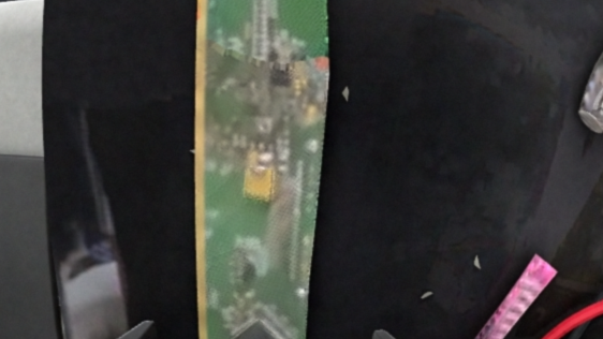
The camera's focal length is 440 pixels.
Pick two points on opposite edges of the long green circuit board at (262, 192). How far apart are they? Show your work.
Actual span ≈ 3.3 cm
Opposite edges: (195, 192), (318, 192)
Apparent span = 318 - 195 = 123 px
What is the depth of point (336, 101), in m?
0.11
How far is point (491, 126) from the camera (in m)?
0.11
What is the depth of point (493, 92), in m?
0.11
